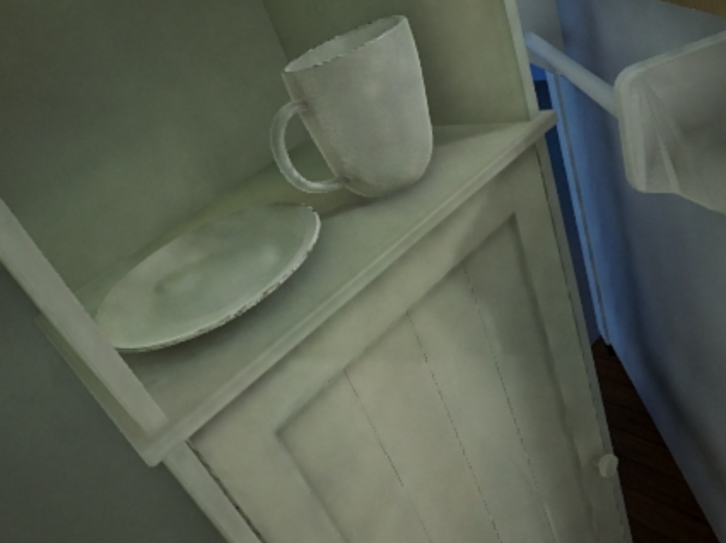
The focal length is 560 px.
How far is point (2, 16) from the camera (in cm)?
46.2
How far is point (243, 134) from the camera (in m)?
0.609
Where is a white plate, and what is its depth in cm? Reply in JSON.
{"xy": [171, 304], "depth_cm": 41.5}
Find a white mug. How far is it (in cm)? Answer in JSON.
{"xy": [383, 128], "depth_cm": 39.0}
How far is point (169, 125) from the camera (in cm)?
56.0
